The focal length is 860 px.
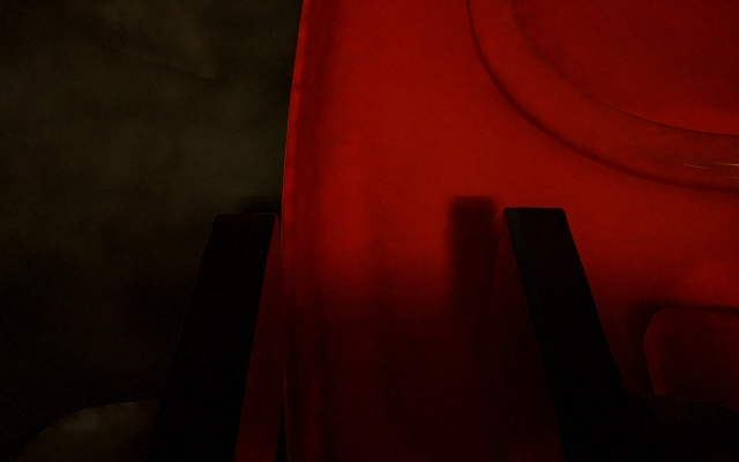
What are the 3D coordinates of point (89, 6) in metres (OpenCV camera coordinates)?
(-0.054, -0.043, 0.164)

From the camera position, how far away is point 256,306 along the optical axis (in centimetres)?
8.0

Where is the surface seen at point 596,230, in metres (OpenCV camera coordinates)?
(0.033, 0.000, 0.125)

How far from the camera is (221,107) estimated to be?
149 millimetres

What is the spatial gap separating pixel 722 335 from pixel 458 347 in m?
0.03

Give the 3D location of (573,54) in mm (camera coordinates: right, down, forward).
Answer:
(33, -29, 139)

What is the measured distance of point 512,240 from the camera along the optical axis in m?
0.09

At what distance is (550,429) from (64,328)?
89 mm

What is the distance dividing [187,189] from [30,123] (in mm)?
35

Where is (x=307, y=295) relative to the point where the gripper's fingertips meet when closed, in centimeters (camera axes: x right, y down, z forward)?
(-1.1, 0.3, 1.9)

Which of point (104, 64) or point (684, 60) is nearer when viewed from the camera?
point (684, 60)

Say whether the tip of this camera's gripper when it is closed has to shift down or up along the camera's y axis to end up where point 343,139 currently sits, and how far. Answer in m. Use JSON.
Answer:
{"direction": "up", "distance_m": 0.020}

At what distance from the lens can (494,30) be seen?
0.449ft

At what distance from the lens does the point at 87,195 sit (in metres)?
0.14

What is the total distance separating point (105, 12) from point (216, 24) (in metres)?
0.02

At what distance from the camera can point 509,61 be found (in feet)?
0.44

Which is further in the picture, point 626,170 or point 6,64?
point 6,64

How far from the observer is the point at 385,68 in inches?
5.54

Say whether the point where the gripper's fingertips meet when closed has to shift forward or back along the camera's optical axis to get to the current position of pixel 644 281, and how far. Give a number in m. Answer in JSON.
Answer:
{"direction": "forward", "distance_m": 0.019}

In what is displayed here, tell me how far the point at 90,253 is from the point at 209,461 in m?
0.08

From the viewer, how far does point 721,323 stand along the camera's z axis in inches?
4.22

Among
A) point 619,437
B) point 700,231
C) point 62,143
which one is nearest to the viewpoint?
point 619,437

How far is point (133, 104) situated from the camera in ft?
0.50

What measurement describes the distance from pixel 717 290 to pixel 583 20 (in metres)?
0.05

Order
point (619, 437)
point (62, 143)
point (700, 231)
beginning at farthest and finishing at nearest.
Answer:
point (62, 143), point (700, 231), point (619, 437)

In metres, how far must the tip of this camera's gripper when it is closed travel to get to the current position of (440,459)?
0.03

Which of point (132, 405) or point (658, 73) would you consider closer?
point (132, 405)
